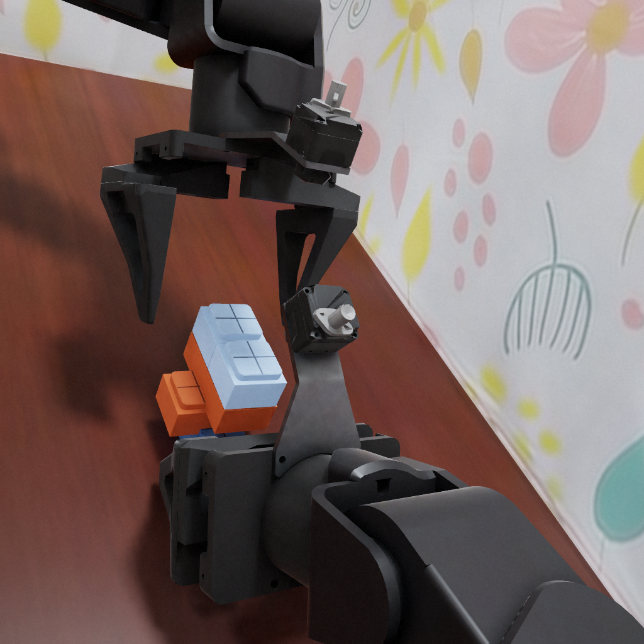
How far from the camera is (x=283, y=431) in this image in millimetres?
315

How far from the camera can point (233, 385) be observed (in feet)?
1.23

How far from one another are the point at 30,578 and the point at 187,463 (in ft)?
0.33

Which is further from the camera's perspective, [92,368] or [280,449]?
[92,368]

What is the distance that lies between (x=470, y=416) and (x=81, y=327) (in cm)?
29.9

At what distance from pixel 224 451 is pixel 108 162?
415 mm

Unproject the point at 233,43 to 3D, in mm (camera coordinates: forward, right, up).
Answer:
(367, -46, 144)

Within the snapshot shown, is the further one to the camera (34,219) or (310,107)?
(34,219)

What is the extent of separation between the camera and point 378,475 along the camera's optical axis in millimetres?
287

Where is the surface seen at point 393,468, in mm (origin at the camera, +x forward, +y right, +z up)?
(291, 29, -60)

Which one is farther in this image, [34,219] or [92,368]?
[34,219]

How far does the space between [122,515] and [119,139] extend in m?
0.43

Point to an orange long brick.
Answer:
[191, 414]

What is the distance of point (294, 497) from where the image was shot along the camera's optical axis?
11.85 inches

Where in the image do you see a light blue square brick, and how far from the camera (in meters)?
[231,375], 0.378 meters

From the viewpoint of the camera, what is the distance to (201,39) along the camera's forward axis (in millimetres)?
368

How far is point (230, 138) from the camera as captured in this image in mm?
366

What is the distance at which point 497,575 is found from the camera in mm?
232

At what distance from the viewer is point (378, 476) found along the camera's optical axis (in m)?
0.29
